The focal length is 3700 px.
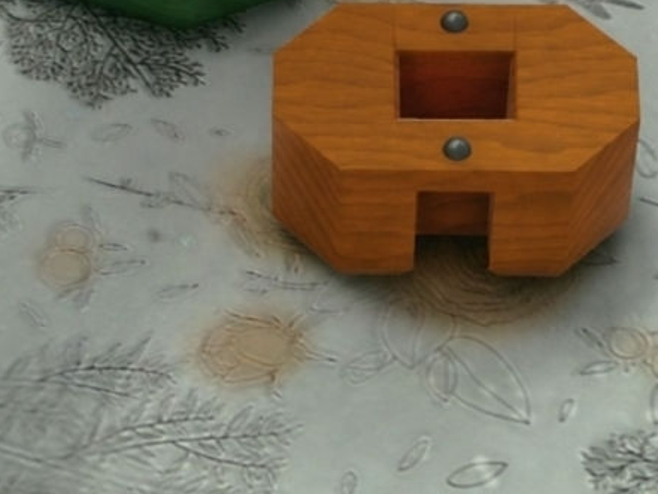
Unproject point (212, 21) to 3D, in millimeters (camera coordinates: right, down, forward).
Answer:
(-26, -51, 829)

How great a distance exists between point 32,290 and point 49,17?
0.248 ft

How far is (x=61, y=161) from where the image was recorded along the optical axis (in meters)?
0.81

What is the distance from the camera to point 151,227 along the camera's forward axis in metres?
0.79

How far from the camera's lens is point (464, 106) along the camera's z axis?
78.7cm

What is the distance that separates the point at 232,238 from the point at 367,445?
0.06m

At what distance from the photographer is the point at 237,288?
0.79 metres

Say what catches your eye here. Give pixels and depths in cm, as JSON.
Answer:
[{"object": "orange octagonal block", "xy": [399, 152], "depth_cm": 75.7}]

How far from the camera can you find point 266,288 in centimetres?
78.5

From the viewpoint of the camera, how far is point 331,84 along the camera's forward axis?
76.8 centimetres

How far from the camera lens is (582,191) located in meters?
0.76

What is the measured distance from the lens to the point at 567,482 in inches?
29.80

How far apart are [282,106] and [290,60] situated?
1.2 cm

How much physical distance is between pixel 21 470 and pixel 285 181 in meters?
0.08

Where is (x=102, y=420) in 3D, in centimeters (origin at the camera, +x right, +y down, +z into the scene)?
(-4.7, 3.6, 76.5)
